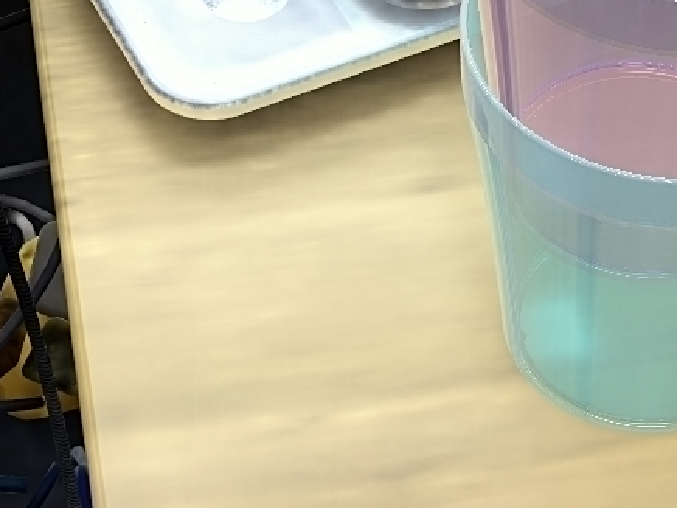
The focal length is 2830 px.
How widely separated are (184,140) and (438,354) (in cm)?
7.8

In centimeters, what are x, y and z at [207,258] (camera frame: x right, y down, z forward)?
(-2.6, 0.1, 57.1)

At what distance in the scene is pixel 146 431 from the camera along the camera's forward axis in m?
0.54

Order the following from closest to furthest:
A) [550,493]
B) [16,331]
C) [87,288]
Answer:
[550,493]
[87,288]
[16,331]

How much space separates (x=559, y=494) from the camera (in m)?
0.53

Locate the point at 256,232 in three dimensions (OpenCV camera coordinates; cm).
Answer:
(-1.7, -0.4, 57.5)

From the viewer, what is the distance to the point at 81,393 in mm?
550

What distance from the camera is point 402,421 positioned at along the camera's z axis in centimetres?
54.4

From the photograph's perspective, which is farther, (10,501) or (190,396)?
(10,501)

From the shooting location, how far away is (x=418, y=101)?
599 millimetres

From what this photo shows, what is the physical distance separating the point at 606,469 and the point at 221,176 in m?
0.11

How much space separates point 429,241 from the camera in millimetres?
573

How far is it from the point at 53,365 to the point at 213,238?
2.988 feet

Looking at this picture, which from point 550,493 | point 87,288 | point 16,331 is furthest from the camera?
point 16,331

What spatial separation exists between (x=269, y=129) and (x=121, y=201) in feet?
0.12

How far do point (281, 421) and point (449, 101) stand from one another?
0.09 m

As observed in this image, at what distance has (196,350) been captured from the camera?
55.5 cm

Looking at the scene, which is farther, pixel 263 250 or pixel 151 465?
pixel 263 250

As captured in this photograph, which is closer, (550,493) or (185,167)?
(550,493)

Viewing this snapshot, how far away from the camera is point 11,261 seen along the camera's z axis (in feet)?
3.85

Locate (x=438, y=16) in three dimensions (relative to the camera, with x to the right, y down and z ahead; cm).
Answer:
(2.1, -5.0, 59.2)

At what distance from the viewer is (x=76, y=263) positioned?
22.46 inches

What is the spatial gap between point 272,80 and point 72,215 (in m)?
0.05
